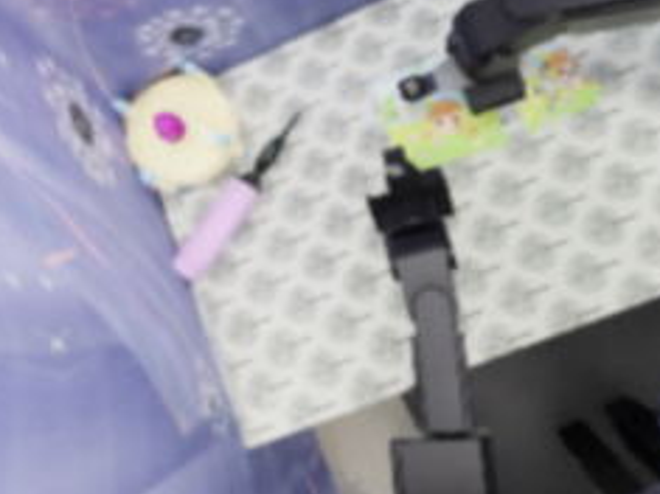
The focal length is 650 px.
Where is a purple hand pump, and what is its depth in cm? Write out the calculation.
Location: (240, 200)
Edge pixels: (183, 274), (298, 112)
Apparent span = √((298 - 183)² + (274 - 112)²) = 199 px
Real span ≈ 27.7 cm
Distance from the camera = focal length · real span / apparent span = 650 · 27.7 / 199 = 90.5 cm
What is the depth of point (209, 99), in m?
0.93
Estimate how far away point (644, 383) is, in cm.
120.7
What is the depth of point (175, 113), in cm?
93.8
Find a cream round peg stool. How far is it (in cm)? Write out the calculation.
Location: (206, 141)
Edge pixels: (132, 156), (229, 103)
Apparent span = √((229 - 132)² + (156 - 103)²) = 111 px
Real span ≈ 16.3 cm
Distance from the camera = focal length · real span / apparent span = 650 · 16.3 / 111 = 95.5 cm
